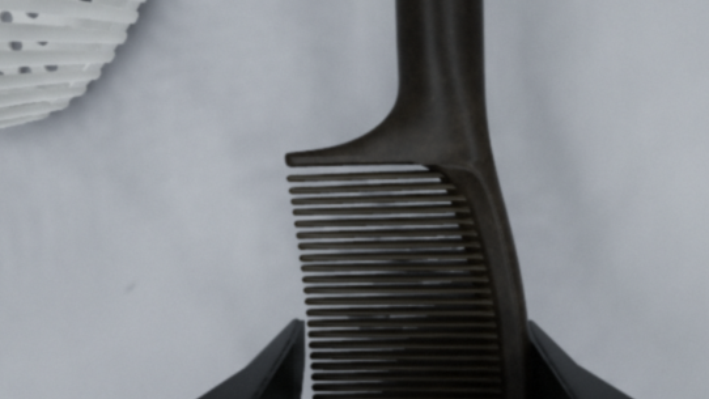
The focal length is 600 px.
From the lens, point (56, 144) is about 197 mm away.
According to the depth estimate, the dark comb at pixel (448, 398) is 137 mm from the camera.
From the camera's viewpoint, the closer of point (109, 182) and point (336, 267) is point (336, 267).
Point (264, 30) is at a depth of 186 mm.
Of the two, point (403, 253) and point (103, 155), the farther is point (103, 155).
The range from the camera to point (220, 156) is 194 mm.
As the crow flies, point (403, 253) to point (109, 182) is 111 mm.
